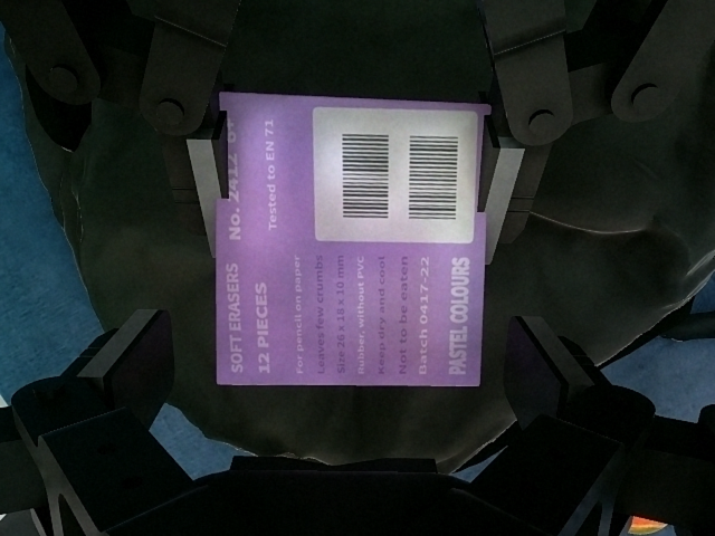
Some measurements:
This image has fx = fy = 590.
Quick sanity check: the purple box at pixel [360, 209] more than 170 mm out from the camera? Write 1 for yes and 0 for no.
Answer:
0
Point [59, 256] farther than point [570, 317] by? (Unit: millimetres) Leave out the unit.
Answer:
78
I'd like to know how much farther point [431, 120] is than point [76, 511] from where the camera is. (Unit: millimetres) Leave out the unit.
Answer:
55
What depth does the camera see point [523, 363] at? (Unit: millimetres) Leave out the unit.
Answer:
136
